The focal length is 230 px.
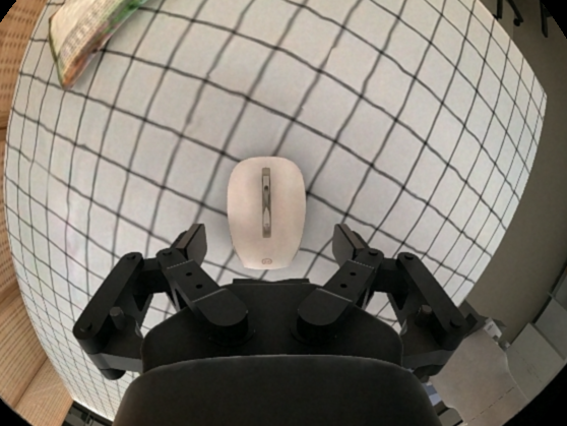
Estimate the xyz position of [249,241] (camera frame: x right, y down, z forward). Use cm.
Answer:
(-2.5, 2.1, 16.7)

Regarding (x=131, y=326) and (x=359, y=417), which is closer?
(x=359, y=417)

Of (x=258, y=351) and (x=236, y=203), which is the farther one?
(x=236, y=203)

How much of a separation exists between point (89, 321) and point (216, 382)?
2.44 inches

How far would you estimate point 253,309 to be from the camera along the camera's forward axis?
0.072 metres

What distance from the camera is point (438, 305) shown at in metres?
0.068

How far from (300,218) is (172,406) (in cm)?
15.5

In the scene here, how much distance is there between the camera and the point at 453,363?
0.845 ft

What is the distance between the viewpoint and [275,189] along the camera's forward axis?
162mm

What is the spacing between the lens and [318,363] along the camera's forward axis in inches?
1.10

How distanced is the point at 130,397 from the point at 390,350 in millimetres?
65

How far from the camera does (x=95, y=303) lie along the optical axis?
6.1 cm

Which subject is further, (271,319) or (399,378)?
(271,319)

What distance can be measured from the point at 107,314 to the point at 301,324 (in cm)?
6.5

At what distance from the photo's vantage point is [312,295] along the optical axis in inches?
2.68

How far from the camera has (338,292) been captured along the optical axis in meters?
0.073

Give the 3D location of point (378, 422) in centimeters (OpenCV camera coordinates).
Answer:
(1.2, 2.6, 1.9)
